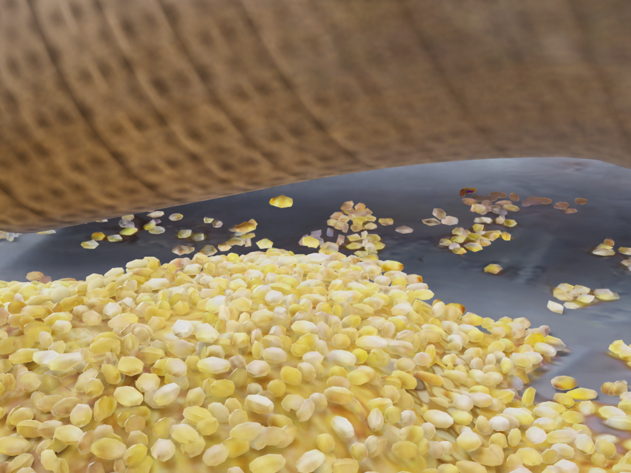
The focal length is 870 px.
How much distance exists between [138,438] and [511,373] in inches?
7.09

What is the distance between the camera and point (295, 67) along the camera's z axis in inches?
18.12

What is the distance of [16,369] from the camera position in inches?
12.98

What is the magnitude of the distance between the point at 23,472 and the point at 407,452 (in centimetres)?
12.4

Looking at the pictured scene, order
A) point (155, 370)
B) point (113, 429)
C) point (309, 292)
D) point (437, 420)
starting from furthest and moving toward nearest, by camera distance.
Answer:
point (309, 292) → point (437, 420) → point (155, 370) → point (113, 429)

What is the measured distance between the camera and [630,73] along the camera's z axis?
1.424 ft

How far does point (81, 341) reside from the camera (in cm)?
34.2

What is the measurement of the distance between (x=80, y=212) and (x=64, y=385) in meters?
0.246

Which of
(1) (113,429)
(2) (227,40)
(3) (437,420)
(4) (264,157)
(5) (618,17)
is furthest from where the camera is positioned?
(4) (264,157)

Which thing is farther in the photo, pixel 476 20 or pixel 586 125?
pixel 586 125

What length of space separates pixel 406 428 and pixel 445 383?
0.200 feet

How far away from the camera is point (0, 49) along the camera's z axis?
1.554 feet

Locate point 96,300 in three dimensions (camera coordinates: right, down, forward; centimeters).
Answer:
(-9.1, 2.7, 36.3)

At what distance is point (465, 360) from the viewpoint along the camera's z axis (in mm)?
384

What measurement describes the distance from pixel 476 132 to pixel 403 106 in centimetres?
5.0

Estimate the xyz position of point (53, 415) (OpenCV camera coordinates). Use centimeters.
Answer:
(-8.8, 6.0, 29.1)

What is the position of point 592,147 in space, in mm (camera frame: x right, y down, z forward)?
(162, -52, 506)

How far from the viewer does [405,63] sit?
0.456 meters

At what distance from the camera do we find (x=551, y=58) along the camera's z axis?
17.47 inches

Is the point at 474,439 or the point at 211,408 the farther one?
the point at 474,439

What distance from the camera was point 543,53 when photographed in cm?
44.3

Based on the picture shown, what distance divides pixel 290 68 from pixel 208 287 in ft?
0.448

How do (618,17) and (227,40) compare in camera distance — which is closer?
(618,17)
